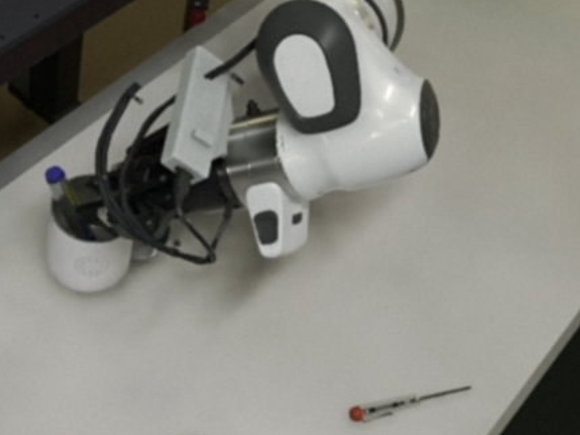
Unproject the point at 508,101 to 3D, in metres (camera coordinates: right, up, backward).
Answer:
(0.284, 0.151, -1.484)

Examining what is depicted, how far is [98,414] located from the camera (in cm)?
112.4

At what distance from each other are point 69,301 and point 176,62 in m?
0.361

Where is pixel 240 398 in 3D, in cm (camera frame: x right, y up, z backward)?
(-4.8, -18.0, -116.3)

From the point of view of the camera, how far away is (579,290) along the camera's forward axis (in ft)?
4.354

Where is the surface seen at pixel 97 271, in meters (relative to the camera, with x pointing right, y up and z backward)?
(-0.191, -0.054, -1.164)

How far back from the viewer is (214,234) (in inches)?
50.05

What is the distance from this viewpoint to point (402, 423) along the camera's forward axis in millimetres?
1182

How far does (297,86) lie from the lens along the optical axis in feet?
3.115

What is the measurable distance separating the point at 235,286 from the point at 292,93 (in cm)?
34.0

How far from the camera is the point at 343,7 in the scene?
3.111 feet

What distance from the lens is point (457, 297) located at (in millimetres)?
1287

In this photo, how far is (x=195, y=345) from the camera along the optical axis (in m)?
1.187

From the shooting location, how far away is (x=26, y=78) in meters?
2.193

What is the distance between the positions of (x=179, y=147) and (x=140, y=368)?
0.301 metres
